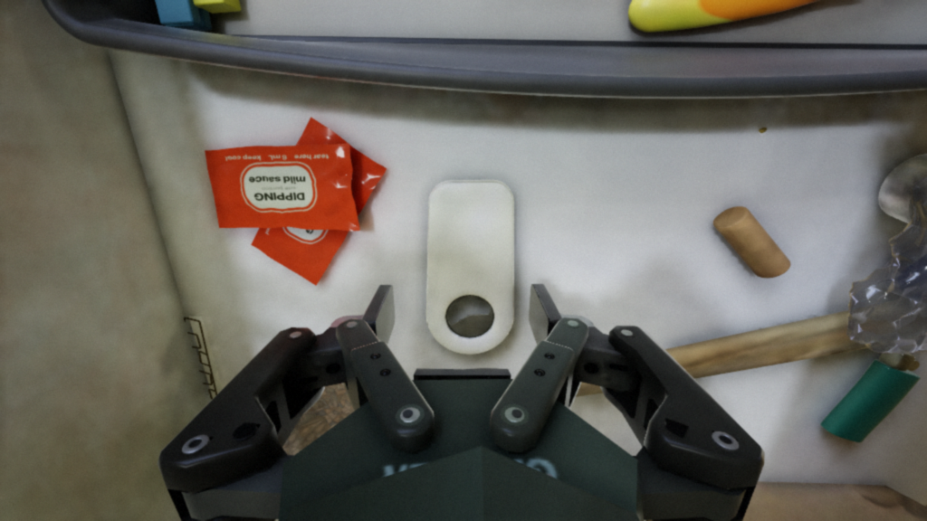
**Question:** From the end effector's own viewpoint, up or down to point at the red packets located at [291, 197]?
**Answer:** up

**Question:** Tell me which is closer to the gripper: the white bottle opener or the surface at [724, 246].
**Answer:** the white bottle opener

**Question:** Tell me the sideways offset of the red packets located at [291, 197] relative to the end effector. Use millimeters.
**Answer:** left by 85 mm

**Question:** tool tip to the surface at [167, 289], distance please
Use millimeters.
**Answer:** 165 mm

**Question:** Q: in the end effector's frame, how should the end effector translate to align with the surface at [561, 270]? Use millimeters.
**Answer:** right by 57 mm / up by 7 mm

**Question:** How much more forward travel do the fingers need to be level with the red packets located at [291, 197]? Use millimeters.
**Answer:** 6 mm

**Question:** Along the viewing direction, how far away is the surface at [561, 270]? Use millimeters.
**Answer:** 202 mm

